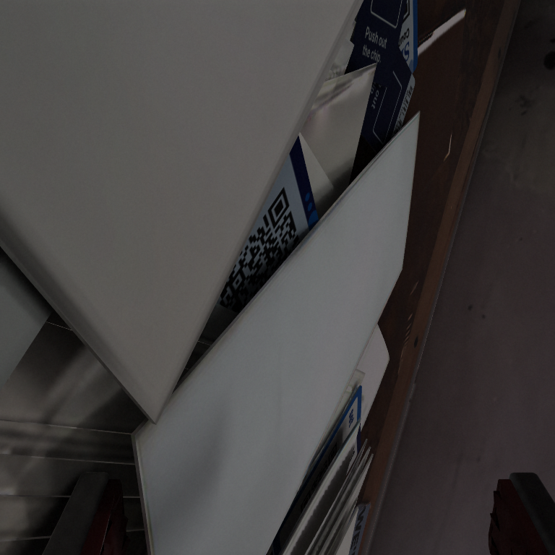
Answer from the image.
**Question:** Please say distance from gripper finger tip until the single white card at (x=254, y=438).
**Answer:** 0.039 m

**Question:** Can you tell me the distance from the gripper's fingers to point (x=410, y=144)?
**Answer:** 0.224 m

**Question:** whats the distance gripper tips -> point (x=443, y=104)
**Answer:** 0.313 m

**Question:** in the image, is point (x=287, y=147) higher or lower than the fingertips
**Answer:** higher

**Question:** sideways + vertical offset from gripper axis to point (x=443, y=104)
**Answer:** 0.094 m right; 0.044 m up

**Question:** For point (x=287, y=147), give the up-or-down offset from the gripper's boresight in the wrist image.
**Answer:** 0.063 m up

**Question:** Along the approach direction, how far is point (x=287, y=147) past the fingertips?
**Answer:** 0.037 m

